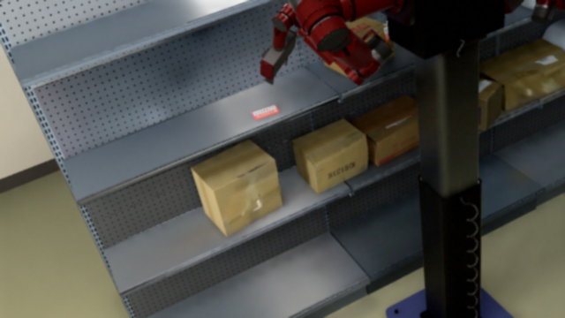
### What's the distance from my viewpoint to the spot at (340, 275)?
282 centimetres

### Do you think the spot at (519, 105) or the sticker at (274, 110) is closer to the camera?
the sticker at (274, 110)

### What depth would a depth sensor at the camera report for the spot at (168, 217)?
260 centimetres

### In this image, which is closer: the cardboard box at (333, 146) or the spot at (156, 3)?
the spot at (156, 3)

